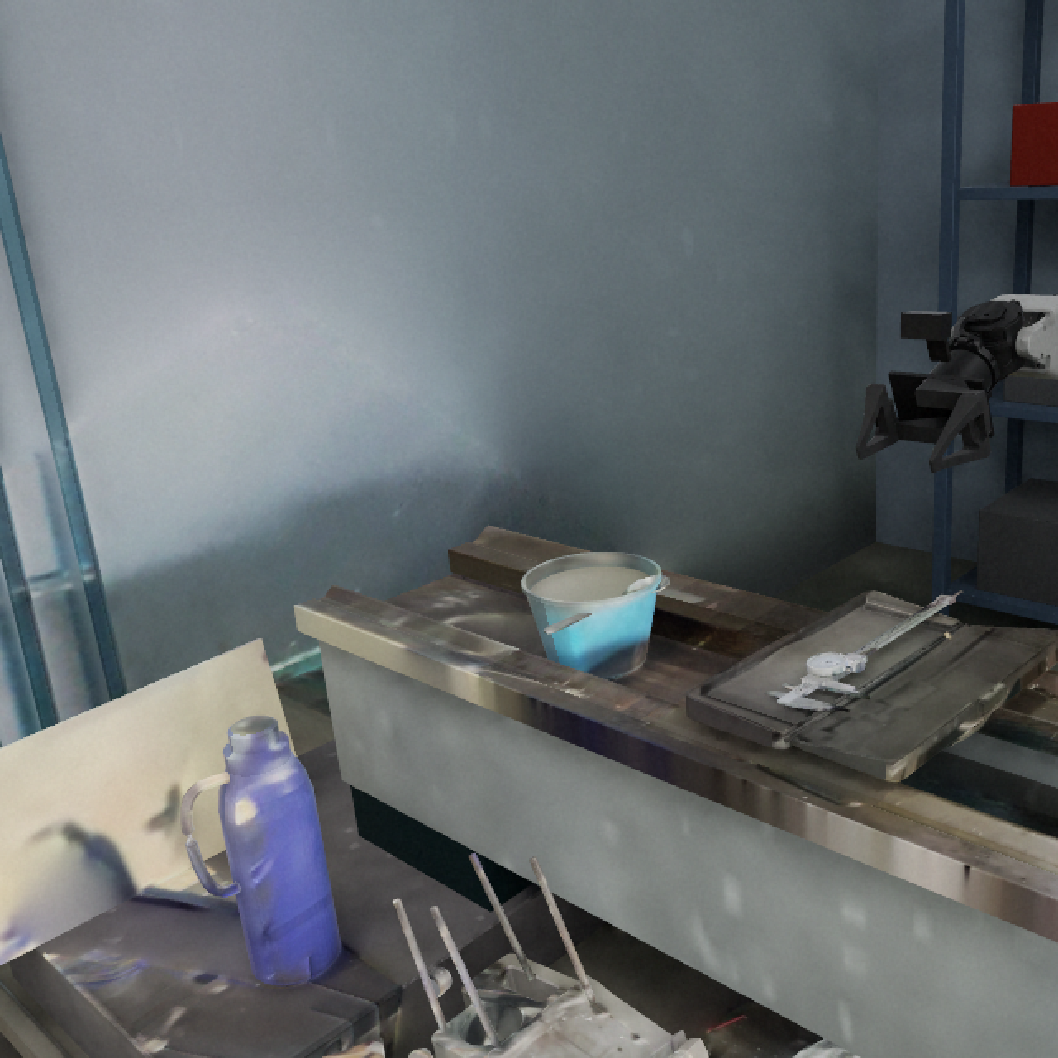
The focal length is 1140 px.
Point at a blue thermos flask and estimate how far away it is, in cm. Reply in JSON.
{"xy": [288, 825], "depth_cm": 120.7}
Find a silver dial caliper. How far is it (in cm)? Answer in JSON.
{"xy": [822, 670], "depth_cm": 106.6}
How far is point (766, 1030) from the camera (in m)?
1.32
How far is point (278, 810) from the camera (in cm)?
119.8
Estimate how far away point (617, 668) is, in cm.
124.4
